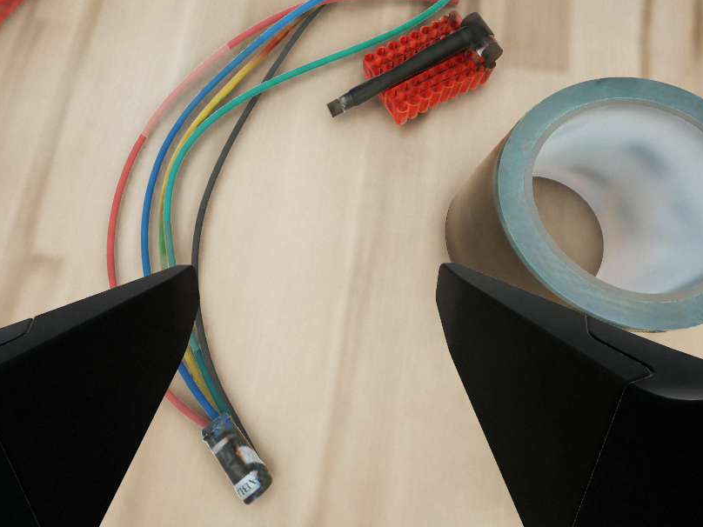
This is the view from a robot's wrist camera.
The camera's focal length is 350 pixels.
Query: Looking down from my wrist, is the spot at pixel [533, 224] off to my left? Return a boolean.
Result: False
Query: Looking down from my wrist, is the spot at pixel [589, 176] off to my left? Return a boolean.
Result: False
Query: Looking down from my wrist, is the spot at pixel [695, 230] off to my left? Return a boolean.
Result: False
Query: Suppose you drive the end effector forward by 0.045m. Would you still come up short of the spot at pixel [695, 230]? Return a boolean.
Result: True
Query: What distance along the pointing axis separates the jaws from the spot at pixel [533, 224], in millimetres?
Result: Approximately 49mm.
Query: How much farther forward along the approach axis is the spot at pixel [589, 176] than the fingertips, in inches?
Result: Approximately 4.7in.
